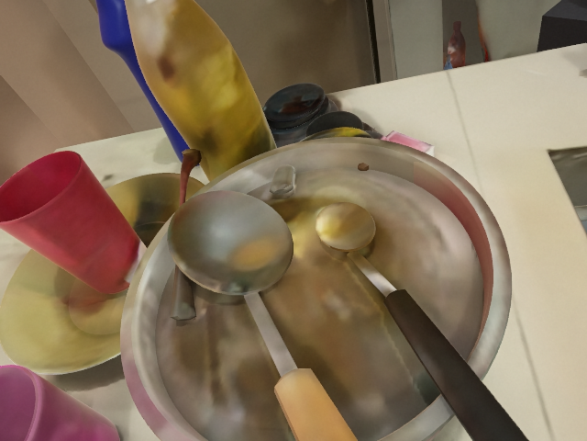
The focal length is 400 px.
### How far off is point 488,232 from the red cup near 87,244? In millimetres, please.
304mm

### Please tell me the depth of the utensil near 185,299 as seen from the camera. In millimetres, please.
256mm

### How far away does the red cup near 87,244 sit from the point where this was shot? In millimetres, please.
336mm

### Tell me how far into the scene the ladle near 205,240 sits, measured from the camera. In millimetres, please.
281mm

